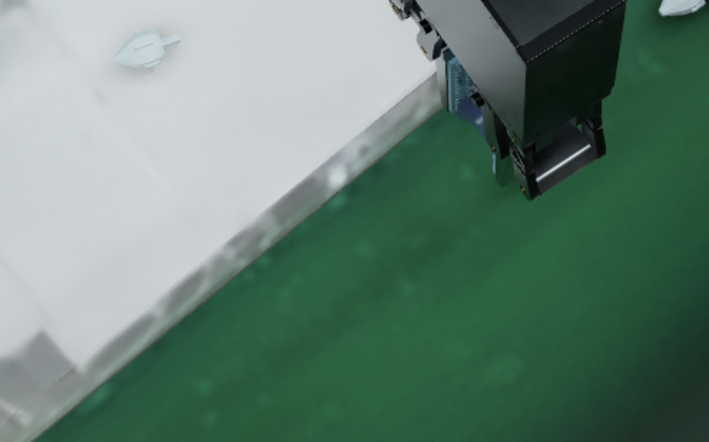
estimated 3D distance, point (404, 408) to point (653, 394):
10.3 cm
range to point (404, 408):
107.4 cm
real distance point (632, 27) to point (307, 439):
22.7 cm
Euclidean point (460, 428)–point (610, 178):
12.6 cm
